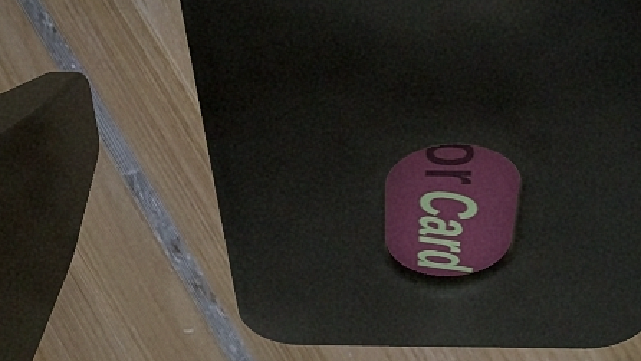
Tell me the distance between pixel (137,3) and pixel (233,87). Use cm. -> 40.4 cm
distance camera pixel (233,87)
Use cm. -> 11.8 cm
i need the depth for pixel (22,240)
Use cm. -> 9.5 cm
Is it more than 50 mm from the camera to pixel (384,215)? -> Yep
